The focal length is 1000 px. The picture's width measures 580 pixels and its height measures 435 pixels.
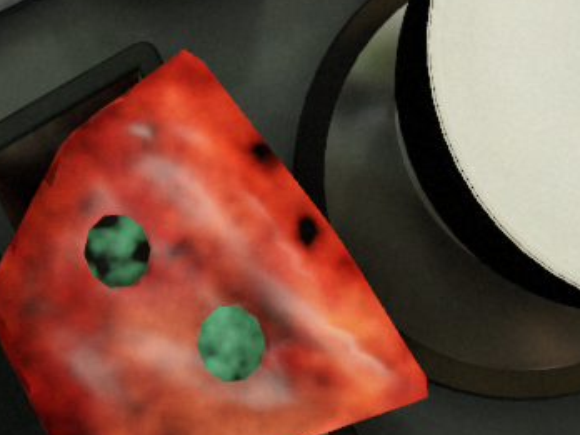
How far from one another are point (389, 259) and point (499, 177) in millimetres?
79

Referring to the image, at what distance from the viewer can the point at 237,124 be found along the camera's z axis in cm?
17.9

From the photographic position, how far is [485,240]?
0.201 metres

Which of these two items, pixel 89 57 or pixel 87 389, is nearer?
pixel 87 389

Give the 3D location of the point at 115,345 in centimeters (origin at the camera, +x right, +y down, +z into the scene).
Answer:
(-3.0, 2.2, 17.2)

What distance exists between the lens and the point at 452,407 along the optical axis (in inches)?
10.38

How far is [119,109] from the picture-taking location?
177mm

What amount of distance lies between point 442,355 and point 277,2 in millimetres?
104

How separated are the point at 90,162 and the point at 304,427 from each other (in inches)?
2.33

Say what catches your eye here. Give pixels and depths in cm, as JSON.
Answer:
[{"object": "red wrapped snack", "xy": [230, 299], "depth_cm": 17.3}]

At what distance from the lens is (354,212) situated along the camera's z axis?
0.250m

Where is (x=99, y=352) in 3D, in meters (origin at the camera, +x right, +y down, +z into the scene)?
(-0.033, 0.023, 0.172)

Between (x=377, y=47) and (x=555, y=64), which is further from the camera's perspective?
(x=377, y=47)

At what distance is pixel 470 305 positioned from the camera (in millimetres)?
252

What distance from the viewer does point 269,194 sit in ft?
0.576

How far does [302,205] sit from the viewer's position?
0.581 ft

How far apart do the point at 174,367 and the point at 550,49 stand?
3.61 inches

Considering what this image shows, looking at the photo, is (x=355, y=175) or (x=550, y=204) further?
(x=355, y=175)
